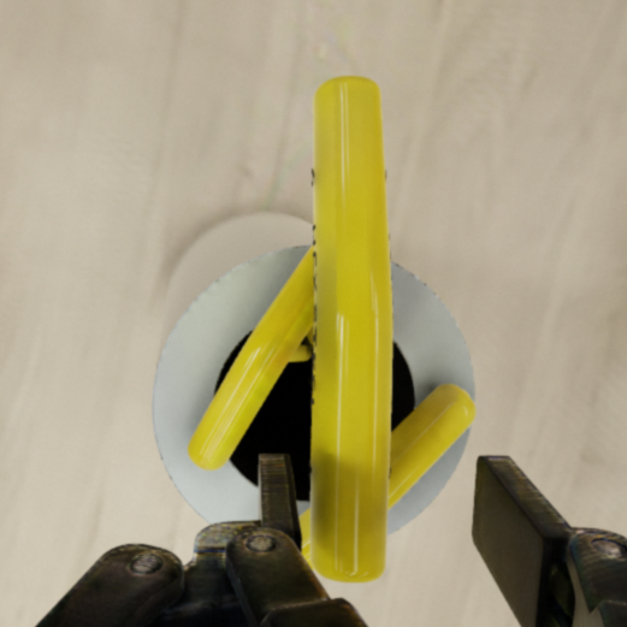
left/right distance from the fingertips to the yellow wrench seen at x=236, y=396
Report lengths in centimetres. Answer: Left: 3.3 centimetres
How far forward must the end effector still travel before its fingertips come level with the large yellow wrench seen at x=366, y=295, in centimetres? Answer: 1.0 centimetres
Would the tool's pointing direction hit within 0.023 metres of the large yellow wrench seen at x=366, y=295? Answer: No
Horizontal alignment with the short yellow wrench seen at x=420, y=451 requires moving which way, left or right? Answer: Right
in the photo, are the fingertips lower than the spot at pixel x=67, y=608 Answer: No
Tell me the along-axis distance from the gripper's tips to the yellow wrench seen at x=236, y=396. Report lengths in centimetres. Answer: 3.6 centimetres
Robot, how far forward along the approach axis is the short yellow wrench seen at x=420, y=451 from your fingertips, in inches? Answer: 1.5 inches
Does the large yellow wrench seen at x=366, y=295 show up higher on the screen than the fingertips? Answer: Yes
